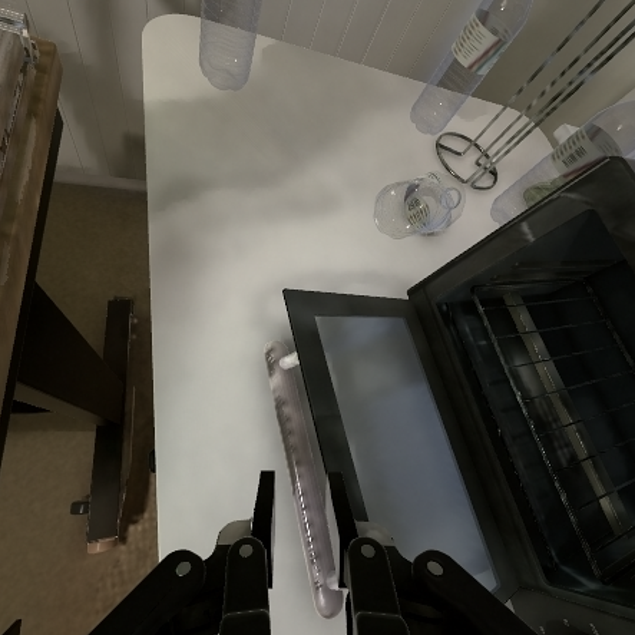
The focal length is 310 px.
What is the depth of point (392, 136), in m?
0.49
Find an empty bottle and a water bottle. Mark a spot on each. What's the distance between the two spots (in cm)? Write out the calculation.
Empty bottle: pixel (435, 202), depth ≈ 32.3 cm
Water bottle: pixel (498, 27), depth ≈ 38.9 cm
Gap across the image ≈ 27.4 cm
Depth gap = 38.9 - 32.3 = 6.6 cm
Straight-line distance = √(gap across the image² + depth gap²) = √(27.4² + 6.6²) = 28.2 cm
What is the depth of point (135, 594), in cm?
8.4
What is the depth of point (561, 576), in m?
0.25
